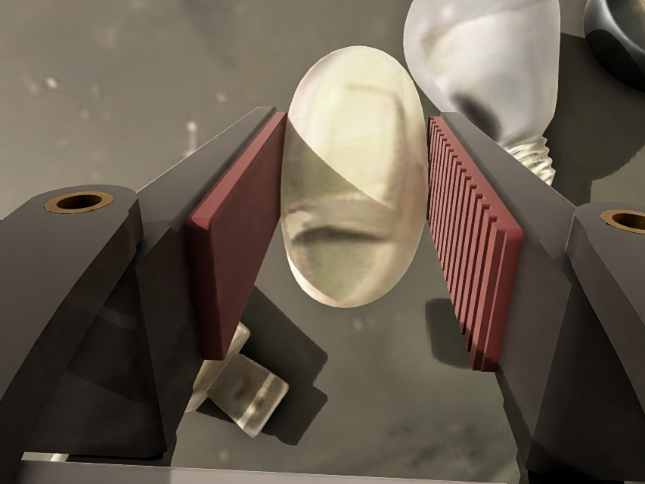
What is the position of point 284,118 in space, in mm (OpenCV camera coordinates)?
(-9, -29, 117)

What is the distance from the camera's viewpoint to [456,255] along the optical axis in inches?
3.26

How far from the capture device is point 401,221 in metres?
0.109

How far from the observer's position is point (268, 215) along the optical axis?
10.0 centimetres

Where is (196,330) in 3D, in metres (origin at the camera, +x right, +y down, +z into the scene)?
(-0.017, 0.012, 0.066)

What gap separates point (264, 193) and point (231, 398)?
9.2cm

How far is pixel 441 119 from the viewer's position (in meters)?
0.117

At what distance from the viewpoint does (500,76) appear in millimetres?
155

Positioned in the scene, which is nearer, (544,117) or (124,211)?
(124,211)

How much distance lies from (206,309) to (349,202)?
4.8 centimetres

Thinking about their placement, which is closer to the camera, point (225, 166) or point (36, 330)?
point (36, 330)

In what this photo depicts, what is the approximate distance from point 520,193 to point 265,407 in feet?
0.393

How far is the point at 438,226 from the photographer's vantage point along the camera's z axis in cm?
9.9

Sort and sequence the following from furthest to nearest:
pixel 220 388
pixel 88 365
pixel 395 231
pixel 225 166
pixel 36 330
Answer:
1. pixel 220 388
2. pixel 395 231
3. pixel 225 166
4. pixel 88 365
5. pixel 36 330

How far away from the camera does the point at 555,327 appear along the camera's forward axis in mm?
48

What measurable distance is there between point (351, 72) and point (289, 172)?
0.027 metres

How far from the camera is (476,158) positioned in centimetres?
8.3
